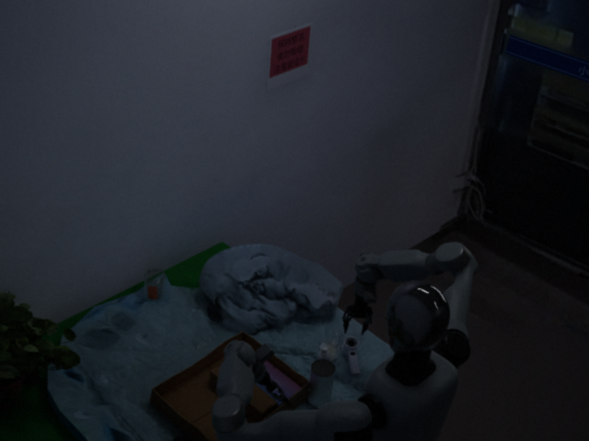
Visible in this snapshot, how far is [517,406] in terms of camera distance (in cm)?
458.7

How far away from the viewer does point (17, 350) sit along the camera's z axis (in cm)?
319.1

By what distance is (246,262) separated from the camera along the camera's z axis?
3.779m

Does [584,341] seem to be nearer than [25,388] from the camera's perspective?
No

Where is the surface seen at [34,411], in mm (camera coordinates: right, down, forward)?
(-882, 648, 3349)

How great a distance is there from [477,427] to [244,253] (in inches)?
56.93

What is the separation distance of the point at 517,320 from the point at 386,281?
2.326 ft

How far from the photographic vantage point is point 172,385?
3435 mm

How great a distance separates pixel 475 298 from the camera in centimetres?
522.9

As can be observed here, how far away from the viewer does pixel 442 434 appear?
441.0cm

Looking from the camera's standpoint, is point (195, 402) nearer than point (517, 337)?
Yes

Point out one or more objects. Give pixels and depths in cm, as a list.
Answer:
- white handheld fan (352, 344): 365.6 cm
- green plant (29, 351): 316.7 cm
- silver cylinder (328, 370): 339.3 cm
- clear cylindrical container (158, 284): 382.0 cm
- crumpled grey cloth (301, 286): 377.9 cm

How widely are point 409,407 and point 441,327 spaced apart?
245mm

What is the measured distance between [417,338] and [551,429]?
215.5 centimetres

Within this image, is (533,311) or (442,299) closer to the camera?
(442,299)

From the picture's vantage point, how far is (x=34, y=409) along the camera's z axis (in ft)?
11.012

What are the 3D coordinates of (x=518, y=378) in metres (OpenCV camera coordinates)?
(1.077, 0.758, 4.746)

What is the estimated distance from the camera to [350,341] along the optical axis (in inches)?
144.34
